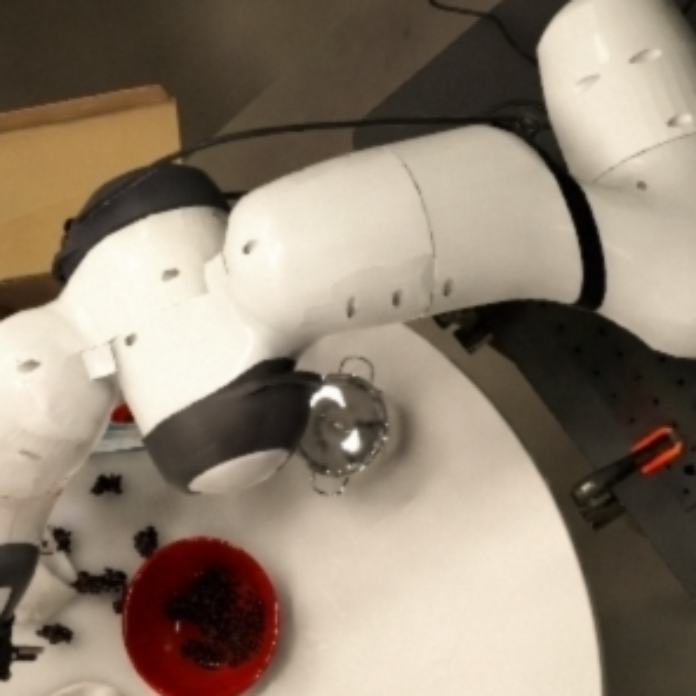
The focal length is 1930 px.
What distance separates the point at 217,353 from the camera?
46.79 inches

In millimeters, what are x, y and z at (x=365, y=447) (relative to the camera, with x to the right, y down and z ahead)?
(16, 93, 1804)

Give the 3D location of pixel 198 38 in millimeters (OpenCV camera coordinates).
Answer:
(-214, -441, 2806)

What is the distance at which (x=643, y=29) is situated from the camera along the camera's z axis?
49.55 inches

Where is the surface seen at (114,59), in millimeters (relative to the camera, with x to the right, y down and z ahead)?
(-340, -417, 2843)

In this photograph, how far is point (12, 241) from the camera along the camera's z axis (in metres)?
1.836

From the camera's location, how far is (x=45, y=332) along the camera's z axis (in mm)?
1218

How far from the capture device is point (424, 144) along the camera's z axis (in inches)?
47.36

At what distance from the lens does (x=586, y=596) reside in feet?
5.867

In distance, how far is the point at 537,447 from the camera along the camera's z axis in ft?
8.430

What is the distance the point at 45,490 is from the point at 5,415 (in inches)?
3.51

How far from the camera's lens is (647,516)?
1.638 m

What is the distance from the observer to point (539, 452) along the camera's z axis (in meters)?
2.568
